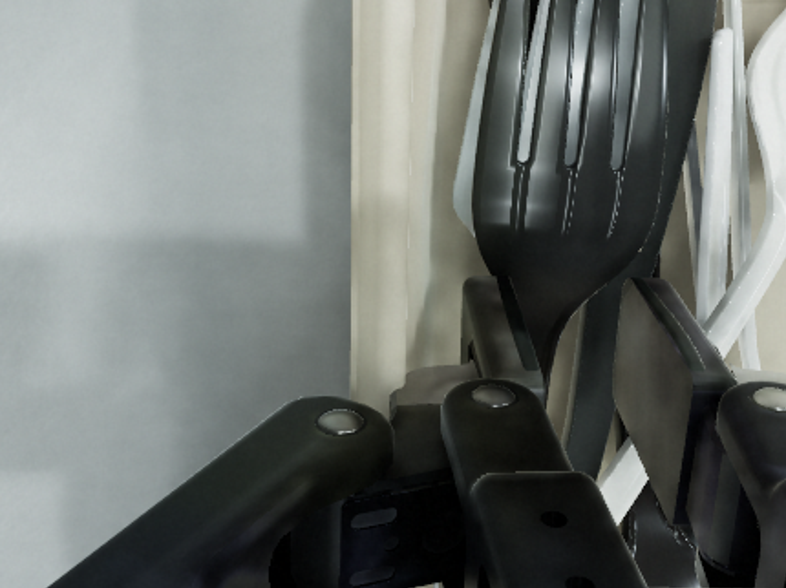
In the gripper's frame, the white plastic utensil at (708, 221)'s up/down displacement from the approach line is 1.6 cm up.
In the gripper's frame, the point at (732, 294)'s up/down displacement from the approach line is 0.4 cm up.
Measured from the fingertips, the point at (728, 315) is 3.0 cm away.
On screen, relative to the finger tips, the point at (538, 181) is higher.
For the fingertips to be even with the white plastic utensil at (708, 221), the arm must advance 0.8 cm.
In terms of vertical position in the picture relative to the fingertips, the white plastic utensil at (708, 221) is further up.
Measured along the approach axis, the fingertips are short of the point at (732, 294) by 0.7 cm.
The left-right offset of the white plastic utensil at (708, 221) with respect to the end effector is 2.4 cm to the right.
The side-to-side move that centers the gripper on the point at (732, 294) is 2.9 cm to the right.
